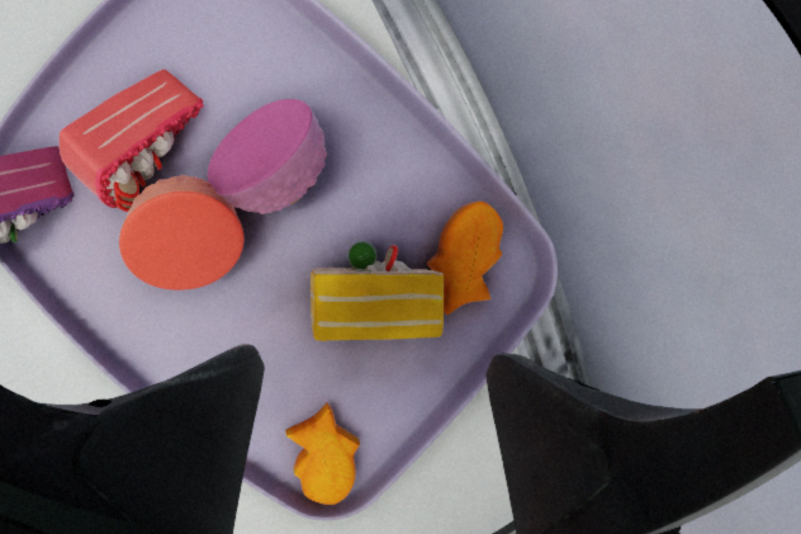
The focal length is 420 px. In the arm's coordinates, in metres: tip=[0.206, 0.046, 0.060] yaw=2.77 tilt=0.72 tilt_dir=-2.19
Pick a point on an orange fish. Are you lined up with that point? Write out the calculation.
Orange fish: pixel (454, 259)
Where the gripper would land if it went straight down: (350, 313)
Offset right in the image ≈ 0.058 m
Offset up in the image ≈ 0.024 m
Image right, in the arm's axes = (cos(yaw), sin(yaw)) = (cos(2.77), sin(2.77)) = (-0.932, 0.363)
Image up, in the arm's axes = (-sin(yaw), cos(yaw)) = (-0.363, -0.932)
Move = offset right × image right + offset up × image up = 0.058 × (-0.932, 0.363) + 0.024 × (-0.363, -0.932) = (-0.063, -0.001) m
Target = tip + move = (0.206, 0.046) + (-0.063, -0.001) = (0.143, 0.045) m
Distance to move = √((-0.063)² + (-0.001)²) = 0.063 m
Lined up (within 0.02 m)? 0.063 ≥ 0.02, so no
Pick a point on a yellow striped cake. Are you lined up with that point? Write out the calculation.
Yellow striped cake: pixel (384, 292)
Where the gripper would land if it went straight down: (350, 313)
Offset right in the image ≈ 0.017 m
Offset up in the image ≈ 0.010 m
Image right, in the arm's axes = (cos(yaw), sin(yaw)) = (cos(2.77), sin(2.77)) = (-0.932, 0.363)
Image up, in the arm's axes = (-sin(yaw), cos(yaw)) = (-0.363, -0.932)
Move = offset right × image right + offset up × image up = 0.017 × (-0.932, 0.363) + 0.010 × (-0.363, -0.932) = (-0.019, -0.003) m
Target = tip + move = (0.206, 0.046) + (-0.019, -0.003) = (0.187, 0.043) m
Distance to move = √((-0.019)² + (-0.003)²) = 0.019 m
Lined up (within 0.02 m)? 0.019 < 0.02, so yes
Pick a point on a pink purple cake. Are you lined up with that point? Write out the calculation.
Pink purple cake: pixel (278, 165)
Where the gripper would land if it went straight down: (350, 313)
Offset right in the image ≈ -0.033 m
Offset up in the image ≈ 0.065 m
Image right, in the arm's axes = (cos(yaw), sin(yaw)) = (cos(2.77), sin(2.77)) = (-0.932, 0.363)
Image up, in the arm's axes = (-sin(yaw), cos(yaw)) = (-0.363, -0.932)
Move = offset right × image right + offset up × image up = -0.033 × (-0.932, 0.363) + 0.065 × (-0.363, -0.932) = (0.007, -0.073) m
Target = tip + move = (0.206, 0.046) + (0.007, -0.073) = (0.213, -0.027) m
Distance to move = √(0.007² + (-0.073)²) = 0.073 m
Lined up (within 0.02 m)? 0.073 ≥ 0.02, so no
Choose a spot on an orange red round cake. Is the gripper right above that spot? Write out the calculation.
Orange red round cake: pixel (160, 240)
Where the gripper would land if it went straight down: (350, 313)
Offset right in the image ≈ -0.085 m
Offset up in the image ≈ 0.036 m
Image right, in the arm's axes = (cos(yaw), sin(yaw)) = (cos(2.77), sin(2.77)) = (-0.932, 0.363)
Image up, in the arm's axes = (-sin(yaw), cos(yaw)) = (-0.363, -0.932)
Move = offset right × image right + offset up × image up = -0.085 × (-0.932, 0.363) + 0.036 × (-0.363, -0.932) = (0.066, -0.064) m
Target = tip + move = (0.206, 0.046) + (0.066, -0.064) = (0.272, -0.018) m
Distance to move = √(0.066² + (-0.064)²) = 0.092 m
Lined up (within 0.02 m)? 0.092 ≥ 0.02, so no
